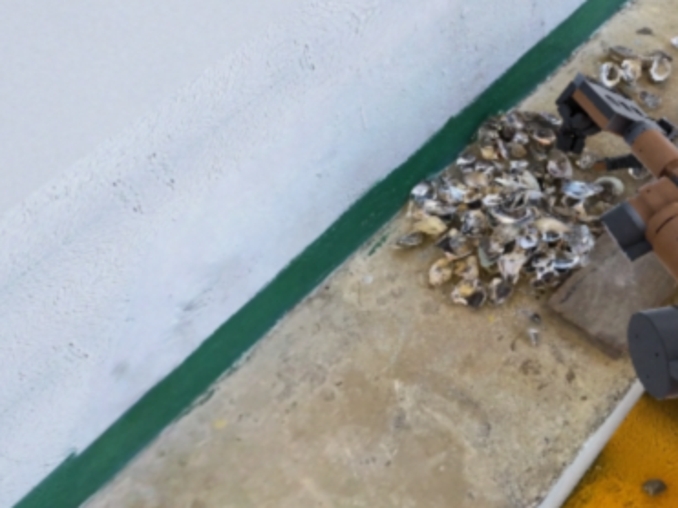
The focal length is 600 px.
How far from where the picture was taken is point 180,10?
0.65 metres

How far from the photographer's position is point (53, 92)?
60.7 cm

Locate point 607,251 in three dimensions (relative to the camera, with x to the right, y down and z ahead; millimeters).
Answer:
(465, -5, 1008)

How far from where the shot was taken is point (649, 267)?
969 mm

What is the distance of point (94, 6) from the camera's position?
58.7 centimetres

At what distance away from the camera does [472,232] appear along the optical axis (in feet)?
3.51

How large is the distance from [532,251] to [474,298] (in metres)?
0.13

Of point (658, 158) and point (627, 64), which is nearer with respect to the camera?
point (658, 158)

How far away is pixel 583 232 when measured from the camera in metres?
0.98

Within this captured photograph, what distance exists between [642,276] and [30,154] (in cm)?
88.6

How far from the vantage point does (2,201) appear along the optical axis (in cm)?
63.4

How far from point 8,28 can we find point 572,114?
851 millimetres

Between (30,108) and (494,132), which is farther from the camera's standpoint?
(494,132)

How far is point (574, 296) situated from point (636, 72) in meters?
0.57

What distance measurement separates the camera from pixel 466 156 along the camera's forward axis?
1.19m

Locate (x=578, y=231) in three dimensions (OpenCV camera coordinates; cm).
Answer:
(40.1, -3.8, 97.9)

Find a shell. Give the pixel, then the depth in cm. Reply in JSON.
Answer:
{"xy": [518, 212], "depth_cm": 101.4}

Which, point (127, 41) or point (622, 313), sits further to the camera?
point (622, 313)
